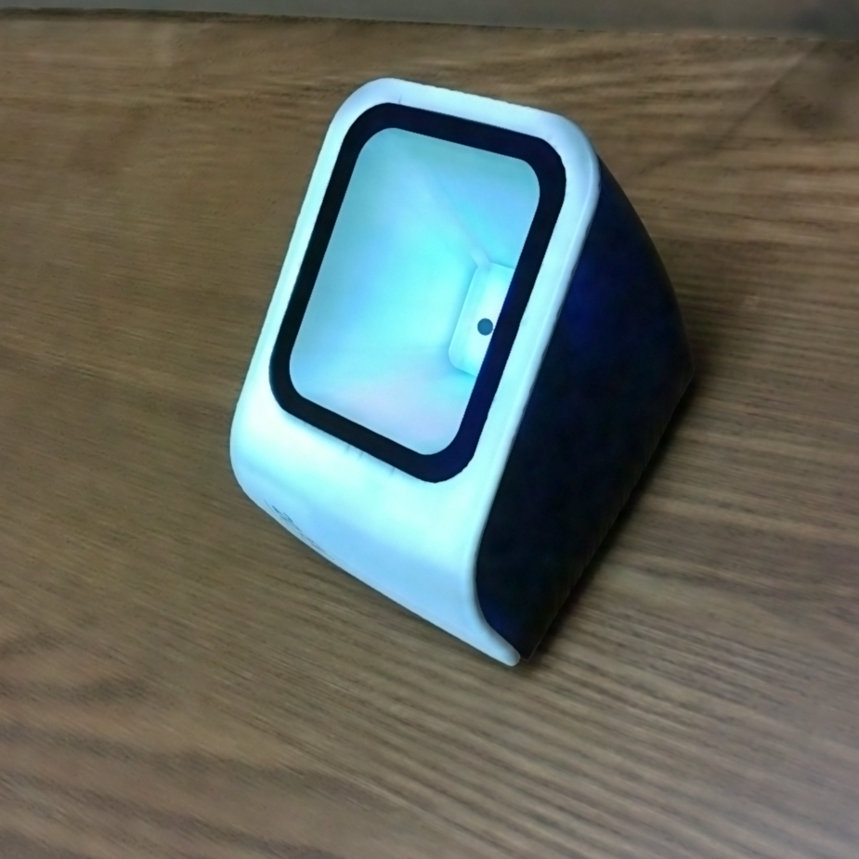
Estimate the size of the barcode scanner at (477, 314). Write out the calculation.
Physical span ≈ 12.2 cm
Endpoints: (344, 569), (577, 125)
Span in pixels = √((577 - 344)² + (569 - 125)²) = 501 px
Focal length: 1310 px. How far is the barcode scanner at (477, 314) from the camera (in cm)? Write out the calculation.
Depth = focal length · physical span / span in pixels = 1310 · 12.2 / 501 = 31.9 cm
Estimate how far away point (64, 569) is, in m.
0.443
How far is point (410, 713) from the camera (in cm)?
34.9
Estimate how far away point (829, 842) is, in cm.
28.2
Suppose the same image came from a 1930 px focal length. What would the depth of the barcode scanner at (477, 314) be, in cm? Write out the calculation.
Depth = focal length · physical span / span in pixels = 1930 · 12.2 / 501 = 47.0 cm
